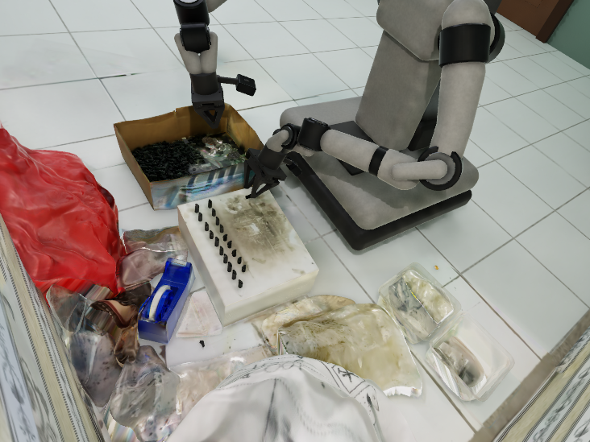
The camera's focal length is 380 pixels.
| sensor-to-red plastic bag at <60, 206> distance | 82.7 centimeters. |
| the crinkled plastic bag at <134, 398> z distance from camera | 73.3 centimeters. |
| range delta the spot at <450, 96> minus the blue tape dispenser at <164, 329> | -12.9 centimeters. |
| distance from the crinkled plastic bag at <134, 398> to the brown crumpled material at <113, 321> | 16.1 centimeters. |
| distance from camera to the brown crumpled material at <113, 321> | 81.0 centimeters. |
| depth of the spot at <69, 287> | 79.3 centimeters. |
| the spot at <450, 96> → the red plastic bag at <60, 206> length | 79.2 centimeters. |
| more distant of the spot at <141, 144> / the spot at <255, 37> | The spot at <255, 37>. |
